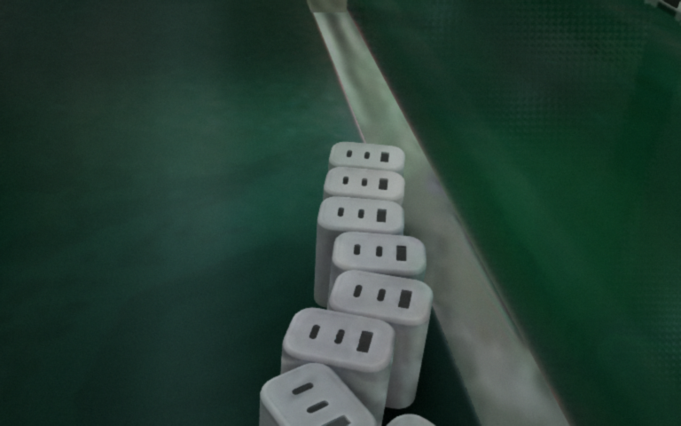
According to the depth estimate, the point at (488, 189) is 49.1 centimeters from the camera.
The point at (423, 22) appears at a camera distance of 78.4 centimeters.
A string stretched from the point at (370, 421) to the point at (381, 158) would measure 20.7 centimeters.
